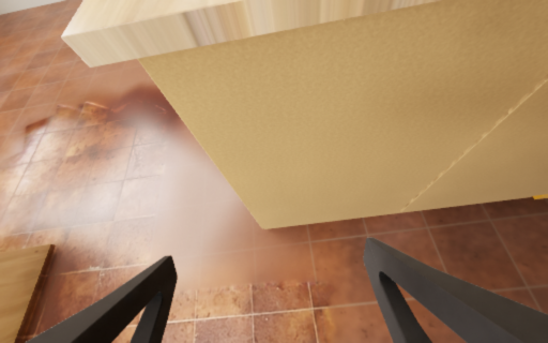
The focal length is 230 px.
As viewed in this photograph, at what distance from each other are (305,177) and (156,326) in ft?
1.436

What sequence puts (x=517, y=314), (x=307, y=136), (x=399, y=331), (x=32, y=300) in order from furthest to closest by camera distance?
(x=32, y=300)
(x=307, y=136)
(x=399, y=331)
(x=517, y=314)

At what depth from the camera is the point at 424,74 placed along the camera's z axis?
0.285 metres

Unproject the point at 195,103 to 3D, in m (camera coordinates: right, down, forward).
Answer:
(-0.102, -0.088, 0.295)

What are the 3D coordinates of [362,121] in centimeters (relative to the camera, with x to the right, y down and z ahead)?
(13.7, -7.7, 35.5)

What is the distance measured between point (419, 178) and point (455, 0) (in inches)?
17.25

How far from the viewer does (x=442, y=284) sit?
63mm

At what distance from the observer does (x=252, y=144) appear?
0.382 m

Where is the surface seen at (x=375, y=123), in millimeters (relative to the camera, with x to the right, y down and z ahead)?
(161, -76, 362)

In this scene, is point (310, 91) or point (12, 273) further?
point (12, 273)

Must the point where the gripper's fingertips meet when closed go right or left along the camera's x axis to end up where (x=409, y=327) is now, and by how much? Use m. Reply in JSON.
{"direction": "right", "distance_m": 0.051}

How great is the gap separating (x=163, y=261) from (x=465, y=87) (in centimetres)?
40.3

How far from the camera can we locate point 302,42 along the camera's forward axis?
23.5 cm

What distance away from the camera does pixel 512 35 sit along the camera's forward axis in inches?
9.79

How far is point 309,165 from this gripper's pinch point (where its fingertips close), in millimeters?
367

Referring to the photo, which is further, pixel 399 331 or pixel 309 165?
pixel 309 165

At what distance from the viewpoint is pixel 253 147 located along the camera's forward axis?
39.1 centimetres

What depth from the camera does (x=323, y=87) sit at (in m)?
0.289

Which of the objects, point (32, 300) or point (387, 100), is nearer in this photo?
point (387, 100)

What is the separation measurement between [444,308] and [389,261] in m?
0.025

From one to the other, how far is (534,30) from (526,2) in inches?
1.86

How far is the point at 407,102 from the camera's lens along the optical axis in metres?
0.326

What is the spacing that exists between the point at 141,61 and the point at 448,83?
37.4 cm

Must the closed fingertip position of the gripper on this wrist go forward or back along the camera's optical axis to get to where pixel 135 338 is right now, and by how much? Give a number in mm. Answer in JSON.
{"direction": "back", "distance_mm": 23}

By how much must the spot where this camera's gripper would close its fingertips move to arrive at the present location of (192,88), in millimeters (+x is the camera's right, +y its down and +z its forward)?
(-97, -140, 167)

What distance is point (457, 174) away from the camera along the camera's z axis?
56.2cm

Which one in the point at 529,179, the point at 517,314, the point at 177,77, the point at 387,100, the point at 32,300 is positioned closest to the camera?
the point at 517,314
